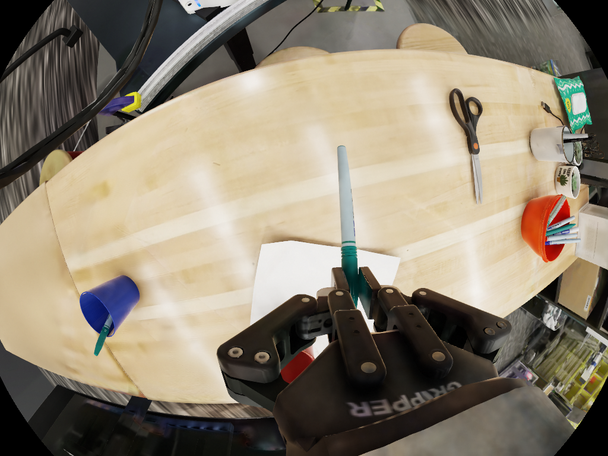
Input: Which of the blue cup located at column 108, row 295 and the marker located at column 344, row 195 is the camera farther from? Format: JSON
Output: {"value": "blue cup"}
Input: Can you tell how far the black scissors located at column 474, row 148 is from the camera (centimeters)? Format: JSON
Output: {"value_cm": 29.5}
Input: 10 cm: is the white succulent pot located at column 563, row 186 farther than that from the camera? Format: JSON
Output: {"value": true}
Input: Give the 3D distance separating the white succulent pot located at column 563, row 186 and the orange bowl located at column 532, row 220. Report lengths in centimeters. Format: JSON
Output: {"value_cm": 19.9}
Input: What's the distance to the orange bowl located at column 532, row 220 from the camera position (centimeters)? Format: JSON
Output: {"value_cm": 30.2}
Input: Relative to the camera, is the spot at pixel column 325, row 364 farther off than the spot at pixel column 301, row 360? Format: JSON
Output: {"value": false}
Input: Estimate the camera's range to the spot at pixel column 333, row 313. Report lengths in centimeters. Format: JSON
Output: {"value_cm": 10.0}
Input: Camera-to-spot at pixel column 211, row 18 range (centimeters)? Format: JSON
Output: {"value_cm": 27.4}
